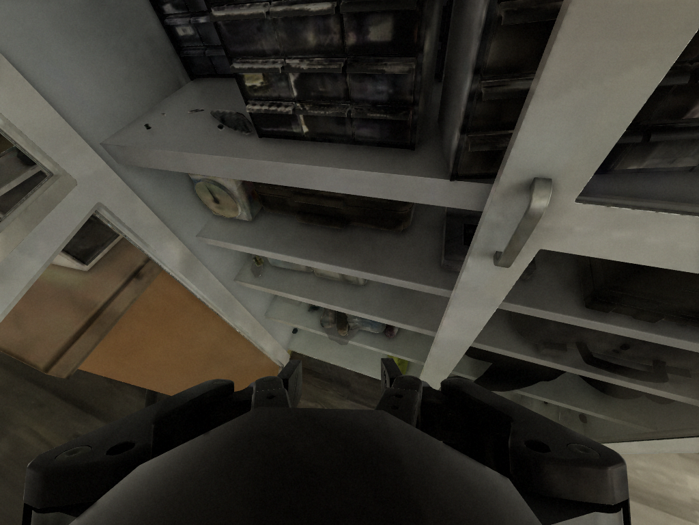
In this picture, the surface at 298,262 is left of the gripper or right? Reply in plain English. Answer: For alignment with the surface at 298,262, the direction of travel is left.
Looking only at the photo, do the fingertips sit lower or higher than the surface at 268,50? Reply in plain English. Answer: In the photo, the fingertips appear lower than the surface at 268,50.
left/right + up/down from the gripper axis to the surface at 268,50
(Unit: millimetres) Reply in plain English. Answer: To center the surface at 268,50 on the tool axis, the gripper moves 81 mm left and 304 mm up.
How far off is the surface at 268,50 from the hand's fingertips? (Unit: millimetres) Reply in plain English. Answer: The gap between the jaw tips and the surface at 268,50 is about 328 mm.
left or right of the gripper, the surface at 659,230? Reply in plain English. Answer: To center on the surface at 659,230, the arm must translate right.
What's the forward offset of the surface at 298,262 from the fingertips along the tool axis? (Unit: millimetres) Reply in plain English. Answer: Ignoring sideways offset, the surface at 298,262 is ahead of the fingertips along the gripper's pointing direction by 416 mm.
